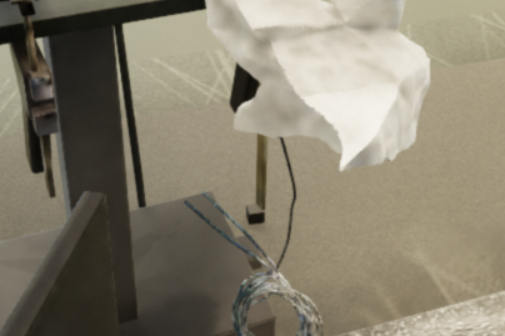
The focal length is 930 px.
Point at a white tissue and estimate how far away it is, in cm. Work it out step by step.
Pixel: (266, 26)
Opposite edges: (220, 40), (401, 19)
Size in the image = sqrt((401 - 220)^2 + (40 - 19)^2) = 182 px
Real size ≈ 9.9 cm
Distance from the camera = focal length * real size / size in the image = 930 * 9.9 / 182 = 50.6 cm
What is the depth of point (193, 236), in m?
1.626
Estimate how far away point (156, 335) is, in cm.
143.6
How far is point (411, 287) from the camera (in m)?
1.724
